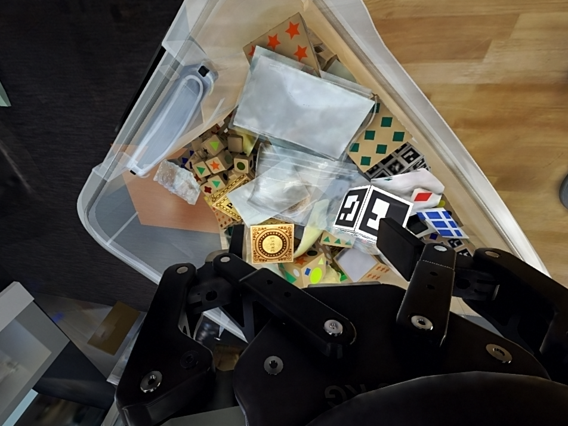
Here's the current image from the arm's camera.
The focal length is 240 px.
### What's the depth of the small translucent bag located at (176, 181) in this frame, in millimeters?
279 millimeters

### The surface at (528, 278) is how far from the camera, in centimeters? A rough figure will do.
10 centimeters

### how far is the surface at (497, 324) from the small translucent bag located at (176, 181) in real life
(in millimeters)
288 millimeters

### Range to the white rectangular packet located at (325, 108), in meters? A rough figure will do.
0.23 meters

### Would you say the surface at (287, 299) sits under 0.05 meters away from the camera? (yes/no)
No

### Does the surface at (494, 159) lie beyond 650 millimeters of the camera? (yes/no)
No

